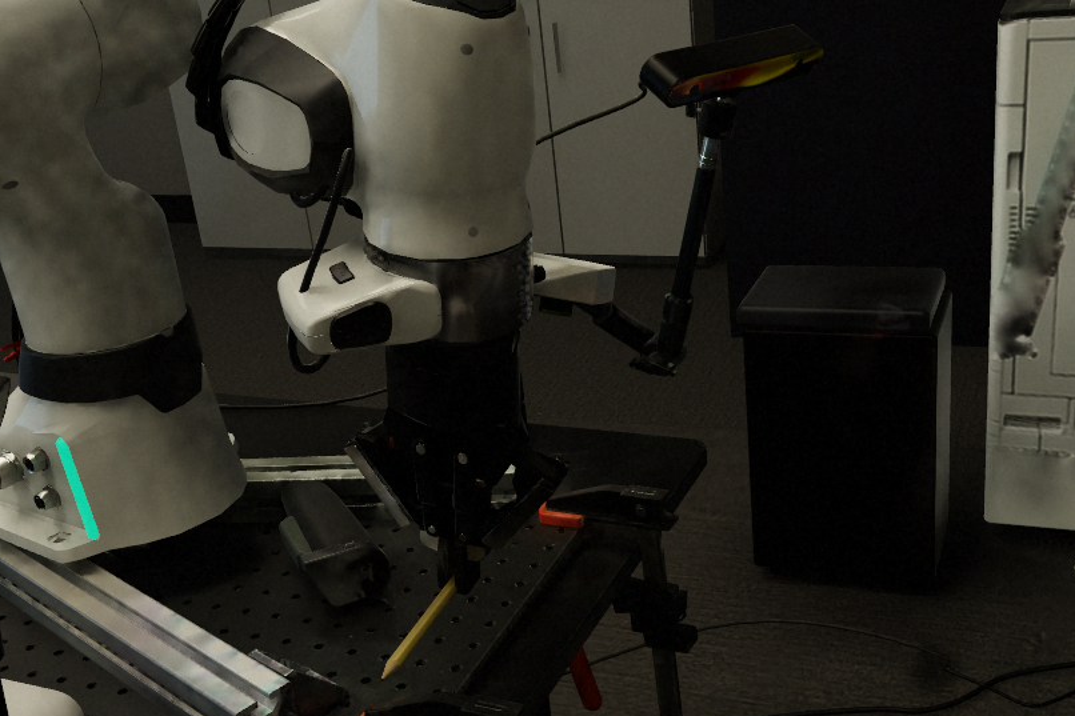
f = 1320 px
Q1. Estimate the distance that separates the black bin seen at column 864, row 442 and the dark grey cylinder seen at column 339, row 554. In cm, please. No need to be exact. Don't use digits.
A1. One hundred forty-two centimetres.

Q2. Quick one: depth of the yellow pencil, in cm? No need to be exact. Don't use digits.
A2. Seventy-eight centimetres.

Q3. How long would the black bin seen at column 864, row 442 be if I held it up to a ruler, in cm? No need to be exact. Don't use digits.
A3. Fifty-two centimetres.

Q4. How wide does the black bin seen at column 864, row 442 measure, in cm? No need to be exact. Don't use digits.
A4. Thirty-four centimetres.

